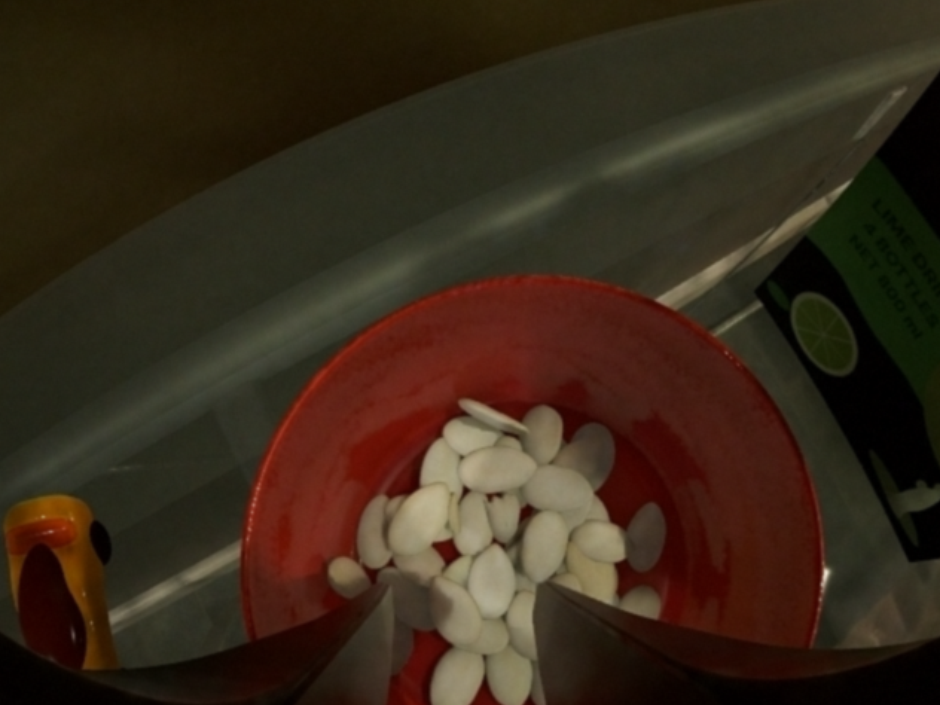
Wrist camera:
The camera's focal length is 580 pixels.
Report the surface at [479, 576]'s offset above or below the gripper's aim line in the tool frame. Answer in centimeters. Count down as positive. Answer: 1.9
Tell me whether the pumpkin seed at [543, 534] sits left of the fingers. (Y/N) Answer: N
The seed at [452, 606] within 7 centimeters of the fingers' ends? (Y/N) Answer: Y
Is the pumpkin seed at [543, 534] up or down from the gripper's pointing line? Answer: down
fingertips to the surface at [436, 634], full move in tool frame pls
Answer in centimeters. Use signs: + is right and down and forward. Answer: -0.6, 3.3, 1.4
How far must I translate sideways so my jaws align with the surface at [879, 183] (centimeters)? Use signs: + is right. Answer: 10.0
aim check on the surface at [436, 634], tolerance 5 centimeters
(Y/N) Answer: Y
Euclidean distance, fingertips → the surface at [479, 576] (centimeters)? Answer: 2.9
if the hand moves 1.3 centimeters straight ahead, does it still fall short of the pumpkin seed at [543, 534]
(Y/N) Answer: Y
